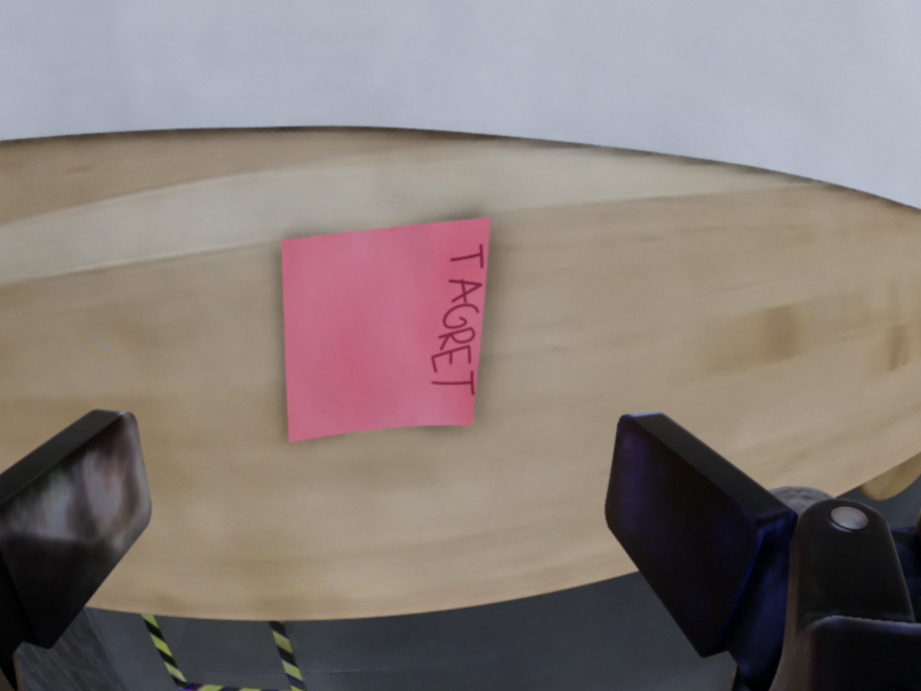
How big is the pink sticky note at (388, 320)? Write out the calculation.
Actual span ≈ 7.6 cm
Endpoints: (380, 227), (398, 427)
Span in the image = sqrt((398 - 380)^2 + (427 - 227)^2) = 201 px
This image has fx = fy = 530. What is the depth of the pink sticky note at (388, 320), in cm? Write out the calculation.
Depth = focal length * actual span / span in the image = 530 * 7.6 / 201 = 20.0 cm
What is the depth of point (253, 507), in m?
0.203
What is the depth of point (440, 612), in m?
1.328
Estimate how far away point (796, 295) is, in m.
0.191
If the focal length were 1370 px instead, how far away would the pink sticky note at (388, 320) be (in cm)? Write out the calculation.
Depth = focal length * actual span / span in the image = 1370 * 7.6 / 201 = 51.8 cm
